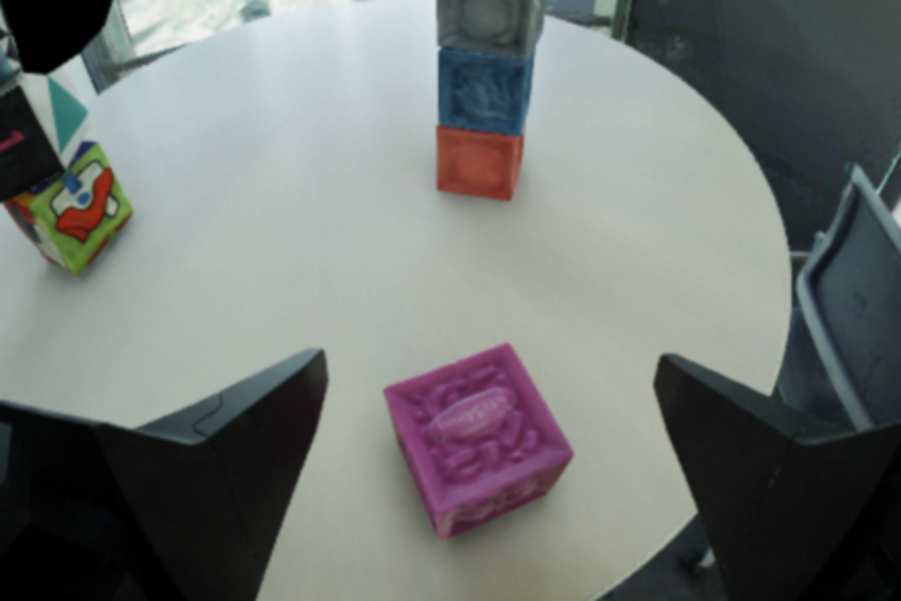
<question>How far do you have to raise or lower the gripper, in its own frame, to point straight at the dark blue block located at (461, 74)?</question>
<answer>Shift 9.2 centimeters up.</answer>
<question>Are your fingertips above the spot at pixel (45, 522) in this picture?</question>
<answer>Yes.</answer>
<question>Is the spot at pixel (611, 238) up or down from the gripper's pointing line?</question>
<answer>The gripper should go down.</answer>
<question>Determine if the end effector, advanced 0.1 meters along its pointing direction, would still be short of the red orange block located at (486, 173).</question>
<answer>Yes.</answer>
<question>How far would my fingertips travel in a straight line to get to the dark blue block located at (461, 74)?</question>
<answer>It's 20.7 centimeters.</answer>
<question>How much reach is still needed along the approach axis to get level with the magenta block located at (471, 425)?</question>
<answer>Around 3.4 centimeters forward.</answer>
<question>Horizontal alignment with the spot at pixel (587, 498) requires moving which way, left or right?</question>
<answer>Hmm, right.</answer>
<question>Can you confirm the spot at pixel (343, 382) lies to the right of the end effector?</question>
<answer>No.</answer>
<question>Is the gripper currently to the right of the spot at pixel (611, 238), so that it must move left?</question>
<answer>No.</answer>
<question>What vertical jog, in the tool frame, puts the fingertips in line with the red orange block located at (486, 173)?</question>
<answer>Go 2.7 centimeters up.</answer>
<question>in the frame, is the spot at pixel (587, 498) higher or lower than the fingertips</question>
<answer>The spot at pixel (587, 498) is lower in the frame.</answer>
